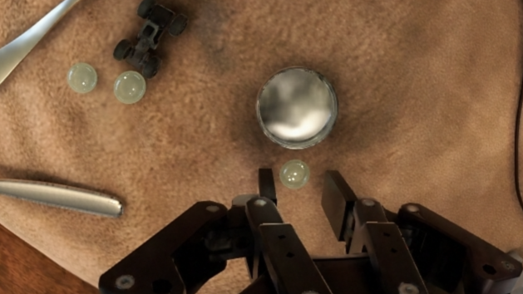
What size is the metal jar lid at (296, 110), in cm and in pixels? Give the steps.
Physical size ≈ 4.3 cm
Edges: (296, 66), (296, 149)
Size in the image = 149 − 66 = 83 px
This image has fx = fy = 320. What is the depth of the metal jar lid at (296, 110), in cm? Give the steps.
Depth = focal length × physical size / size in the image = 320 × 4.3 / 83 = 16.6 cm
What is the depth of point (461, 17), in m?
0.15
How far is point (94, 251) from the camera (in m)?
0.20
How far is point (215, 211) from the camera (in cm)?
11.5
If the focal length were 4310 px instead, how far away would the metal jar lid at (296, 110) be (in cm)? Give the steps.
Depth = focal length × physical size / size in the image = 4310 × 4.3 / 83 = 223.3 cm
